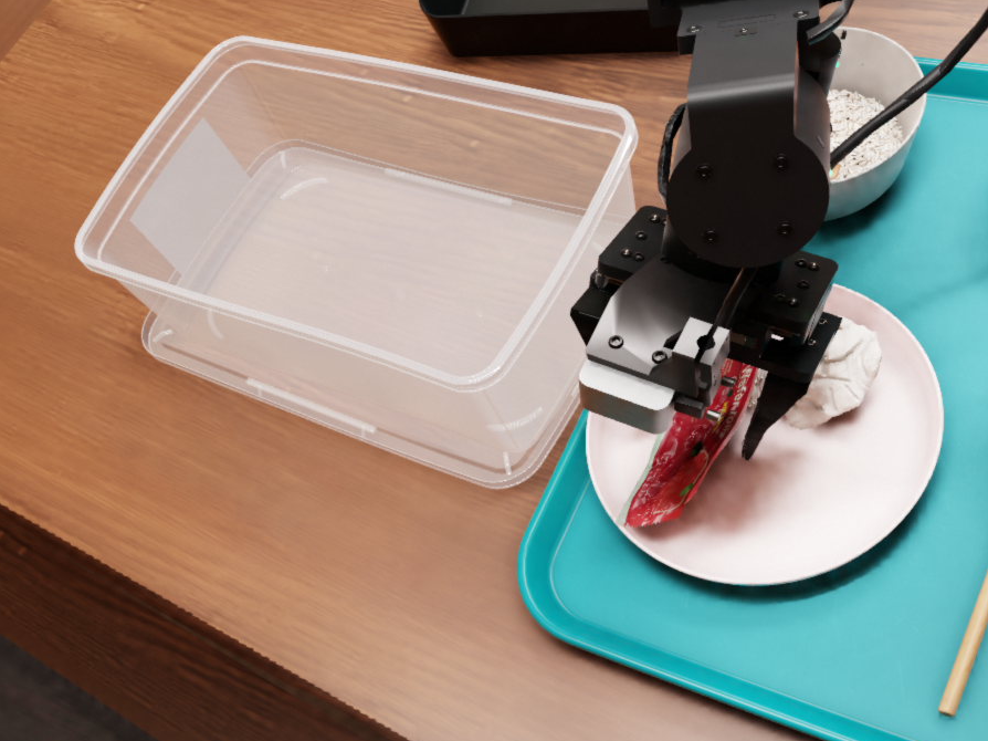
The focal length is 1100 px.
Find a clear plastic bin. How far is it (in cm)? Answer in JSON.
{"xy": [386, 175], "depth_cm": 75.4}
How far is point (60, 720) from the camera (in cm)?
56.4
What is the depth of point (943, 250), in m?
0.618
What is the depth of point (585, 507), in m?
0.613
